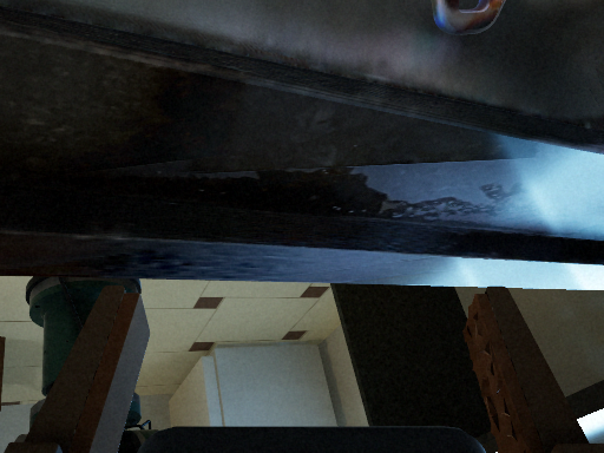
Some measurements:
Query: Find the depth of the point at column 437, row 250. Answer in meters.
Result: 0.339m
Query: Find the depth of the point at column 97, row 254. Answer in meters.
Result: 0.257m
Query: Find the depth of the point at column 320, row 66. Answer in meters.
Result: 0.247m
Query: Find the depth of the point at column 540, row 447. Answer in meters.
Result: 0.083m
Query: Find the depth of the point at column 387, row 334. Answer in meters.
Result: 1.892m
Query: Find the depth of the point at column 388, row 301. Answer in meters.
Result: 1.980m
